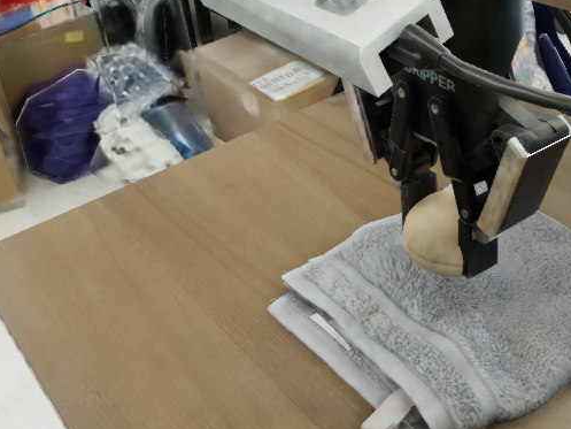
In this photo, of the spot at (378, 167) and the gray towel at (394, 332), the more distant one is the spot at (378, 167).
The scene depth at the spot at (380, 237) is 54.0 cm.
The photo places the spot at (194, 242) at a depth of 61.4 cm.
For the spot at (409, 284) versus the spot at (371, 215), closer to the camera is the spot at (409, 284).
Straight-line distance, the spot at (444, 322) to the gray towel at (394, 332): 2.9 cm.
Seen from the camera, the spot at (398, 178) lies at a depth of 46.7 cm.
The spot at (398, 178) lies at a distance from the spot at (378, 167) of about 19.6 cm.
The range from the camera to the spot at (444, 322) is 46.1 cm.
